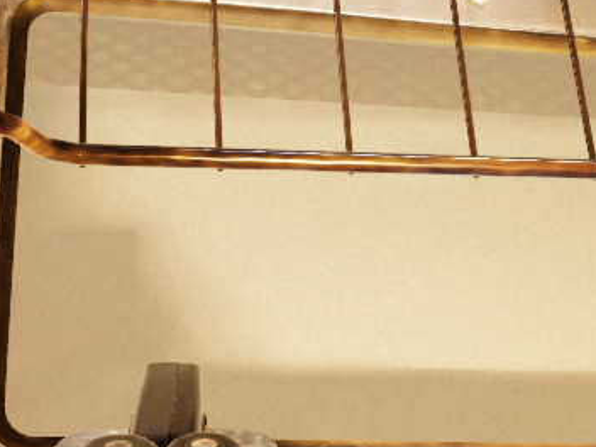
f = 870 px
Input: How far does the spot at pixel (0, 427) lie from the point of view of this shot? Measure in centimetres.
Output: I'd say 22.3 cm.
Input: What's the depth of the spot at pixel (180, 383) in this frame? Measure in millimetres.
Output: It's about 156 mm away.
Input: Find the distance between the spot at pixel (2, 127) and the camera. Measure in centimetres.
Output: Approximately 14.7 cm.
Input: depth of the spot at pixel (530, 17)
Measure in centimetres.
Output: I'd estimate 30.1 cm.
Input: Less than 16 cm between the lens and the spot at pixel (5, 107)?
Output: No.
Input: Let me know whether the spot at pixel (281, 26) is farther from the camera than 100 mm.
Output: Yes.
